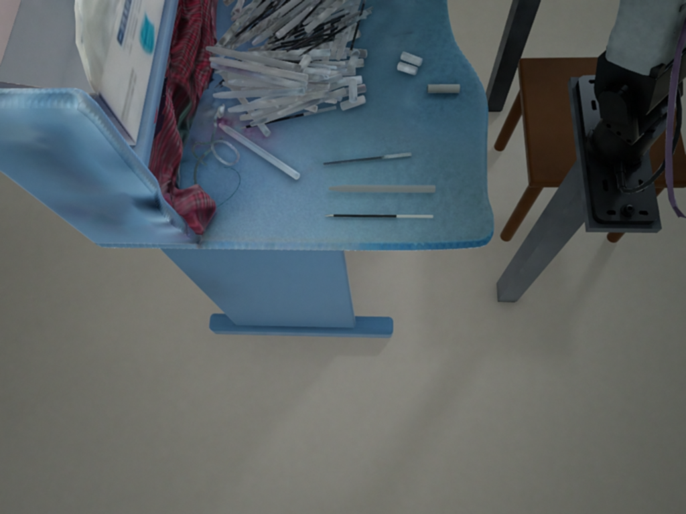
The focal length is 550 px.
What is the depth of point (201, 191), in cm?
64.5
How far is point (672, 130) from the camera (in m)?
0.517
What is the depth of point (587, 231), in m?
0.641
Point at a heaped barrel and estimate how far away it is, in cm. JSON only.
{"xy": [277, 13], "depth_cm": 73.5}
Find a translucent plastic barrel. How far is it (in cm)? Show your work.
Position in the image: (390, 189)
Opposite edges: (329, 188), (435, 189)
Apparent size = sqrt((435 - 329)^2 + (189 - 188)^2) = 106 px
Physical size ≈ 12.8 cm
Distance = focal length * physical size / apparent size = 550 * 12.8 / 106 = 66.4 cm
